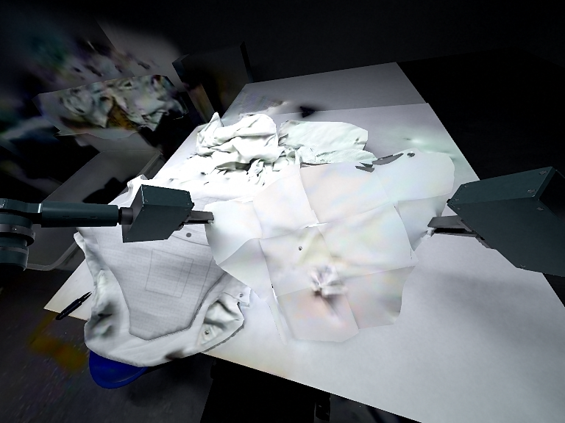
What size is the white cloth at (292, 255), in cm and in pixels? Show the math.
Actual size ≈ 48.7 cm
Edge pixels: (218, 265), (428, 238)
Apparent size = √((428 − 218)² + (265 − 238)²) = 212 px
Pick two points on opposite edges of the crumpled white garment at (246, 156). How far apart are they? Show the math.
Actual size ≈ 13.2 cm
Edge pixels: (246, 139), (246, 169)
Apparent size = 169 − 139 = 30 px
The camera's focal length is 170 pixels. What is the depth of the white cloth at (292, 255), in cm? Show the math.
Distance = focal length × actual size / apparent size = 170 × 48.7 / 212 = 39.1 cm
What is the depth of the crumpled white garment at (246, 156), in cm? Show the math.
Distance = focal length × actual size / apparent size = 170 × 13.2 / 30 = 74.8 cm
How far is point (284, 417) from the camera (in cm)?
79.9
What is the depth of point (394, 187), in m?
0.376
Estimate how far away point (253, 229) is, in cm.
45.7
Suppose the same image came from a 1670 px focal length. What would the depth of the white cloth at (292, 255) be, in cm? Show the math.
Distance = focal length × actual size / apparent size = 1670 × 48.7 / 212 = 383.6 cm
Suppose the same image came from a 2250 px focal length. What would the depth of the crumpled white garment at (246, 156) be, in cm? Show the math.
Distance = focal length × actual size / apparent size = 2250 × 13.2 / 30 = 990.0 cm
